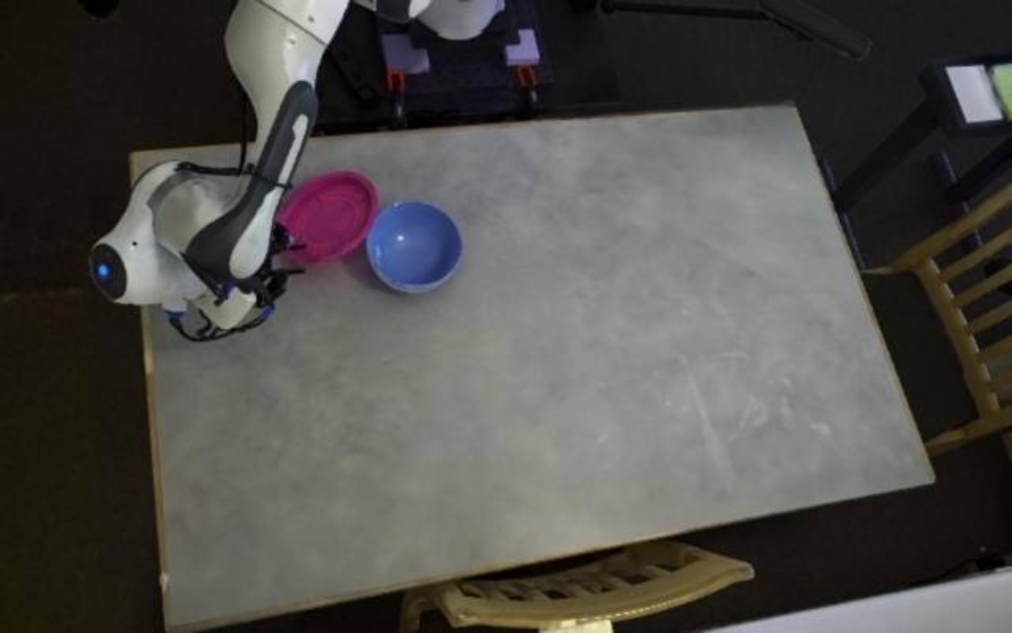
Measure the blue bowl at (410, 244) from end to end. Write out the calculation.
Real size: about 14.6 cm
Edge pixels: (379, 212), (445, 278)
Size in the image = sqrt((445 - 379)^2 + (278 - 212)^2) = 93 px
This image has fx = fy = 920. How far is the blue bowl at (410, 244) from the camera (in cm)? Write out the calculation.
Distance from the camera = focal length * real size / size in the image = 920 * 14.6 / 93 = 144.4 cm
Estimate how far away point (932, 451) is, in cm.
203.0
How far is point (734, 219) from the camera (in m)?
1.637
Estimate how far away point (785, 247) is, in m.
1.632
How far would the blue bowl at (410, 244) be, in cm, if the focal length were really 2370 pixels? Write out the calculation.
Distance from the camera = focal length * real size / size in the image = 2370 * 14.6 / 93 = 372.1 cm
